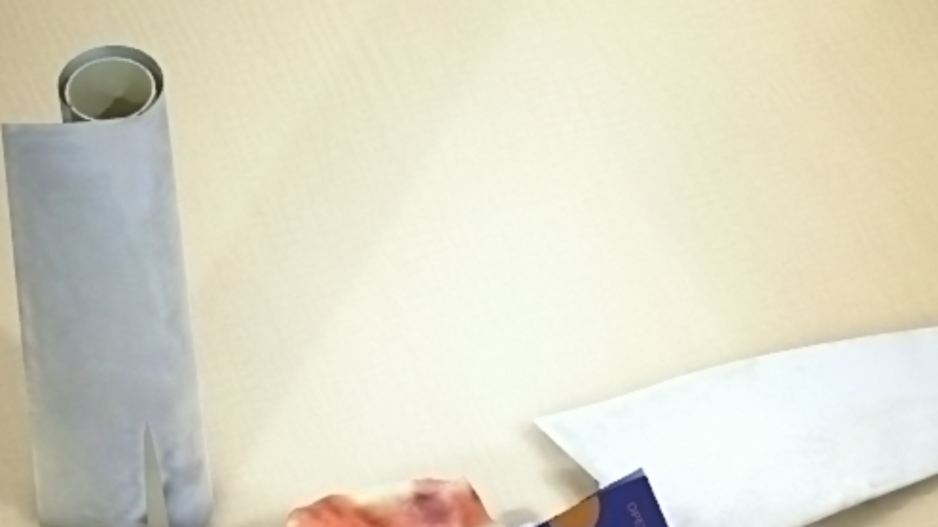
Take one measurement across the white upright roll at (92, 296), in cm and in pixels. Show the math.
Real size ~ 7.4 cm
Endpoints: (19, 304), (187, 288)
Size in the image = sqrt((187 - 19)**2 + (304 - 288)**2) = 169 px
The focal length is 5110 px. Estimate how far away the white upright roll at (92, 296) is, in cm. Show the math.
Distance from the camera = focal length * real size / size in the image = 5110 * 7.4 / 169 = 223.8 cm
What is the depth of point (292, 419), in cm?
240.1
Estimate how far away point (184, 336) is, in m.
2.26
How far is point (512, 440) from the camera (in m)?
2.39
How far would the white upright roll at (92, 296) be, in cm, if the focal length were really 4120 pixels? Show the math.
Distance from the camera = focal length * real size / size in the image = 4120 * 7.4 / 169 = 180.4 cm
